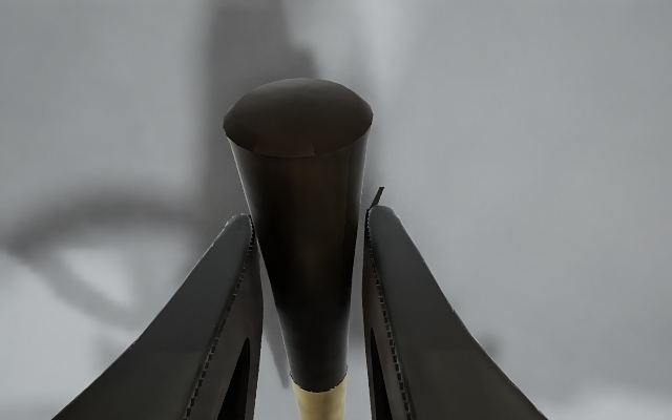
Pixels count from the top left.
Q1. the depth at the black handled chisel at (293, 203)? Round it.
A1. 7 centimetres

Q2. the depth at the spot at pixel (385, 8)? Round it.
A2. 11 centimetres

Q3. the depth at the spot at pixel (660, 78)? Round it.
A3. 11 centimetres

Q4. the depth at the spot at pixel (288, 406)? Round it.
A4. 16 centimetres

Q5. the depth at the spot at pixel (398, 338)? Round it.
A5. 6 centimetres

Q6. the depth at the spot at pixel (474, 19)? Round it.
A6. 11 centimetres

